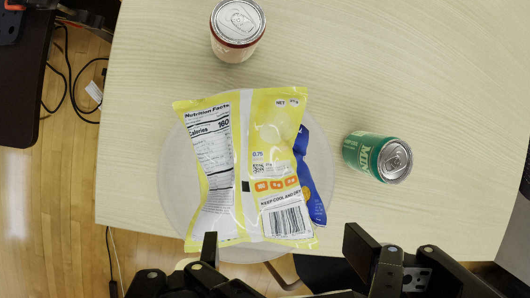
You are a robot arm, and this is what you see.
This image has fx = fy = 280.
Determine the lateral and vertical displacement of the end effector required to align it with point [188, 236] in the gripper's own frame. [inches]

2.7 in to the left, 1.5 in down

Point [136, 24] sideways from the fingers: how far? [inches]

6.1 in to the left

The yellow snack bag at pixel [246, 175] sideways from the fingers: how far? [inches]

0.6 in to the left

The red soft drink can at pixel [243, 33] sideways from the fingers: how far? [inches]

0.6 in to the left

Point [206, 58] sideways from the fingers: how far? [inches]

2.3 in to the left

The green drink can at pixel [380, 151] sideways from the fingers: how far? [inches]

5.5 in to the right

